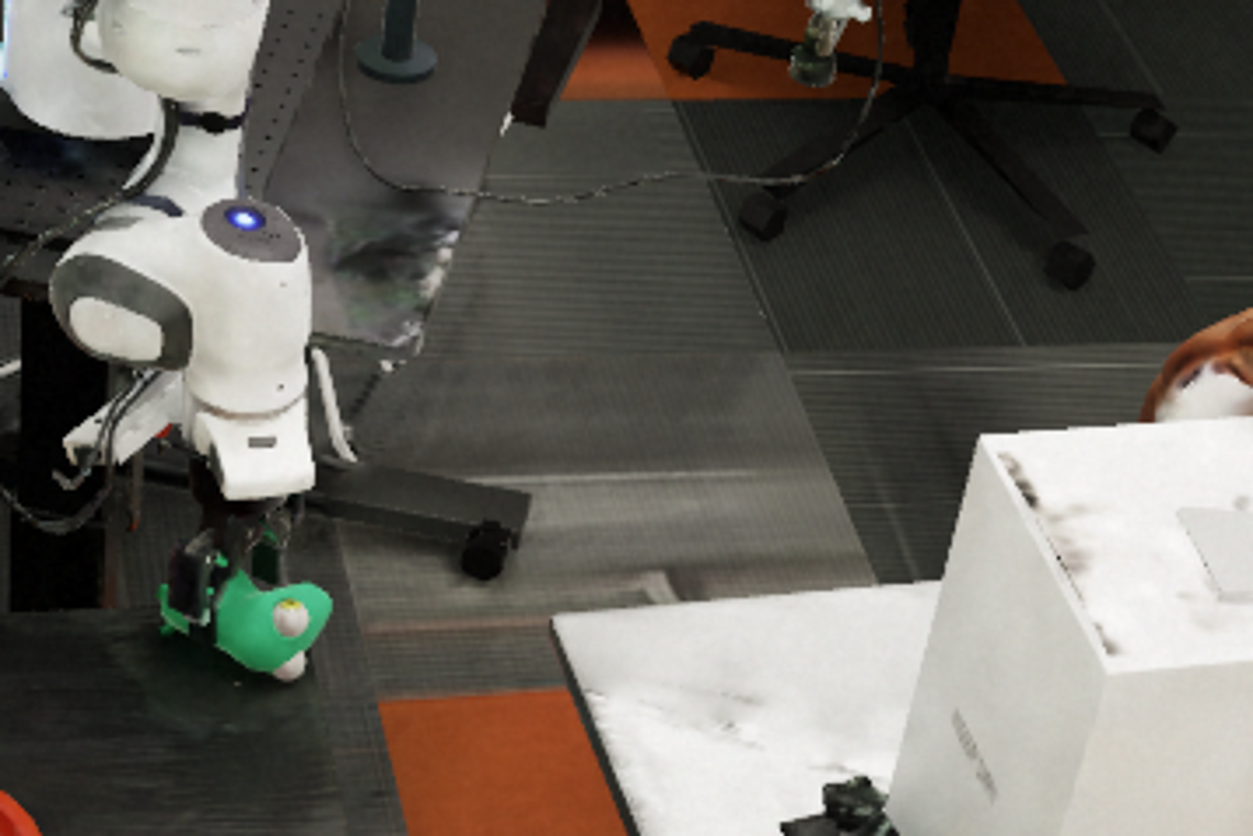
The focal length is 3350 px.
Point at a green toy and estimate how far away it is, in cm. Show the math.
Pixel: (250, 638)
Opposite edges: (247, 667), (284, 587)
Size in the image = sqrt((284 - 247)^2 + (667 - 587)^2) = 88 px
Physical size ≈ 6.5 cm
Distance from the camera = focal length * physical size / size in the image = 3350 * 6.5 / 88 = 247.4 cm
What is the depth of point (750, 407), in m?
4.129
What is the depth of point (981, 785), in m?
2.356
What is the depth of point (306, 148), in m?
2.750
